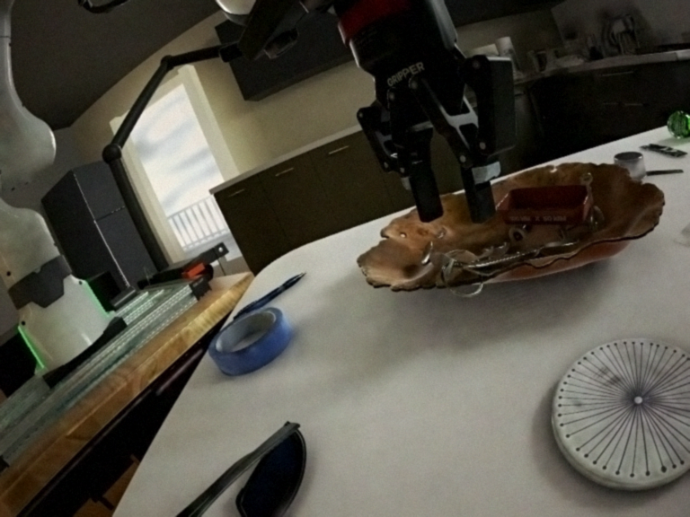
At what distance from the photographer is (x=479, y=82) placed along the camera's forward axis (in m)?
0.16

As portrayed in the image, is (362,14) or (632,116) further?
(632,116)

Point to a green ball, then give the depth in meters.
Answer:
[683, 127], 0.378 meters

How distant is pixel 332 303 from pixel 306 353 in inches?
3.44

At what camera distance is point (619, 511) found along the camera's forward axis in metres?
0.09

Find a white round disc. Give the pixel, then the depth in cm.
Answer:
[634, 424], 11.4 cm

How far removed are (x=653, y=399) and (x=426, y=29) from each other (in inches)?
9.83

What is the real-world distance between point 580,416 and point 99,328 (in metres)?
0.59

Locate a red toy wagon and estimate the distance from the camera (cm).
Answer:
(517, 212), 30.6 cm

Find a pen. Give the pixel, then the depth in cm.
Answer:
(262, 301), 46.4 cm

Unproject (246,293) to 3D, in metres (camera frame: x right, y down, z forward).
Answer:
(-0.161, 0.058, 0.542)

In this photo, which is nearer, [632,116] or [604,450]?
[604,450]

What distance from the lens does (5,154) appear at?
12.16 inches

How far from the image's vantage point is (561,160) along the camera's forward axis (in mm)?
549

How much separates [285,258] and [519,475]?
55.6 centimetres

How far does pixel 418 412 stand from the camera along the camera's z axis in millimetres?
206

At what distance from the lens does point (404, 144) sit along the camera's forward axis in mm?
234

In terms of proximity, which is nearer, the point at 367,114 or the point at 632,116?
the point at 367,114

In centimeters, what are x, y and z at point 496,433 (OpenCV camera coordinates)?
(8.7, 10.1, 16.5)

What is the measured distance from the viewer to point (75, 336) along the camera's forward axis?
38.6cm

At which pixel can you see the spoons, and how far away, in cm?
(562, 247), 24.4 cm

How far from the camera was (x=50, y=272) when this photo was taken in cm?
37.0

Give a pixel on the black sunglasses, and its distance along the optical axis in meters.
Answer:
(262, 492), 0.179 meters
